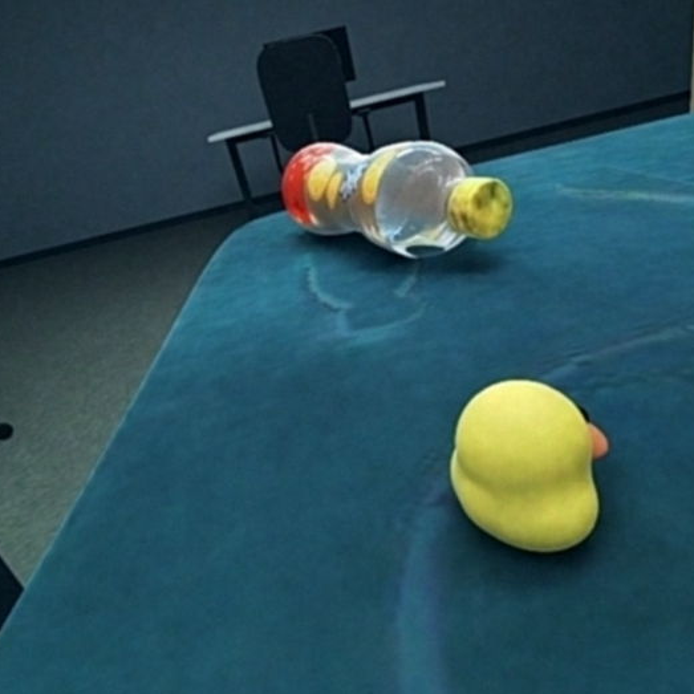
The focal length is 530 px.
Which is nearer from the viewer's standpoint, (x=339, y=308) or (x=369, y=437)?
(x=369, y=437)

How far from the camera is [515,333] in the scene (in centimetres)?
21.0

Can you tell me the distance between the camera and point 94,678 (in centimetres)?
11.5

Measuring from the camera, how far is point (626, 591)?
103 millimetres

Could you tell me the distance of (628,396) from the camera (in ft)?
0.517

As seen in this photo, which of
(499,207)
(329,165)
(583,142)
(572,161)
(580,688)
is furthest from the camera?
(583,142)

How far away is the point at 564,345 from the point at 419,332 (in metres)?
0.062

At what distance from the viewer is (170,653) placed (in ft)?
0.382

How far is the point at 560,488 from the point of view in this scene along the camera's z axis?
10.5 centimetres

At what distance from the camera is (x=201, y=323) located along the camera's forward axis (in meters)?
0.309

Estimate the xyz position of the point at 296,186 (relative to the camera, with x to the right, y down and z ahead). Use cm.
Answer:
(-3.7, -11.9, 40.1)

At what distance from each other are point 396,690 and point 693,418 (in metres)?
0.107

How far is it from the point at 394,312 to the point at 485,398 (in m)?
0.145

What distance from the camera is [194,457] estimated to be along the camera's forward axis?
0.184m

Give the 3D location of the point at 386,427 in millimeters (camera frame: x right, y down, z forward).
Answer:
(13, 26, 173)

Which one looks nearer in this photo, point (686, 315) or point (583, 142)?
point (686, 315)

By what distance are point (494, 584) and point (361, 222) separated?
0.821 ft
